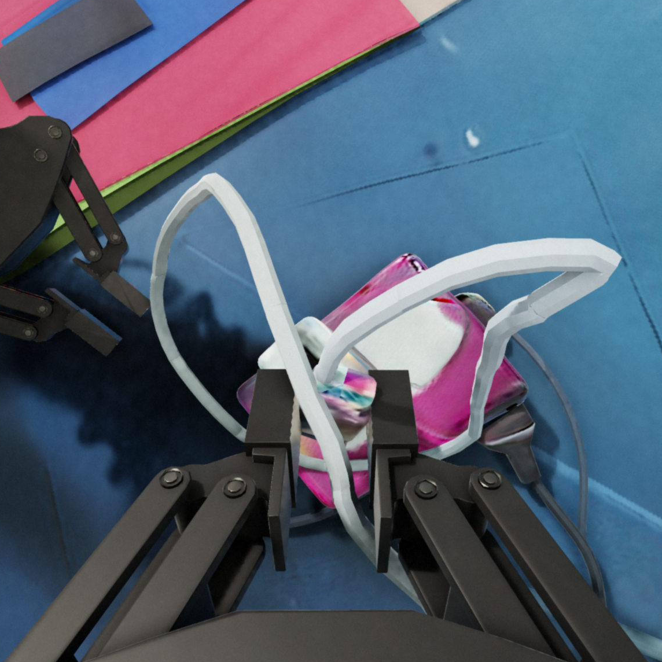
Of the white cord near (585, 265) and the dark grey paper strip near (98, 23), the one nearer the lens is the white cord.
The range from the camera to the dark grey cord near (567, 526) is 22.6 centimetres.
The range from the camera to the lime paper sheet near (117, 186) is 30.3 centimetres.
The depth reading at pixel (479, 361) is 12.0 centimetres.
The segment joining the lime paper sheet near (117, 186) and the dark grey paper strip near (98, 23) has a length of 10.0 centimetres.
